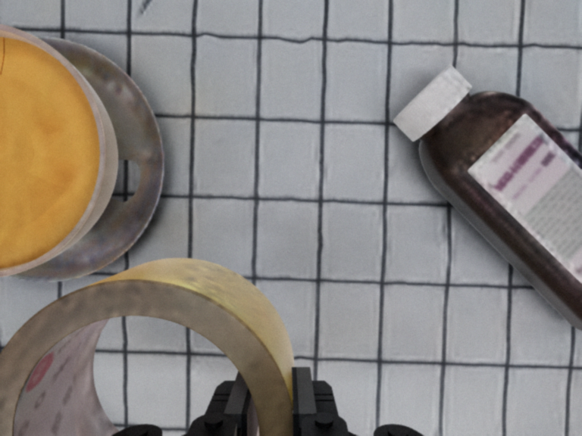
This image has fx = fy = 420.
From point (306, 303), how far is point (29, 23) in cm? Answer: Best guess: 23.2 cm.
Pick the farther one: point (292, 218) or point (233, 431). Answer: It's point (292, 218).
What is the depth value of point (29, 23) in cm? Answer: Its depth is about 24.5 cm.
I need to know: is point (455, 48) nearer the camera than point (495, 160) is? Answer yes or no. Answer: No
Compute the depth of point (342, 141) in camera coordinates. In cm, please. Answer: That's 24.8 cm.
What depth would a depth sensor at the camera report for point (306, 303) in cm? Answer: Depth: 25.0 cm.
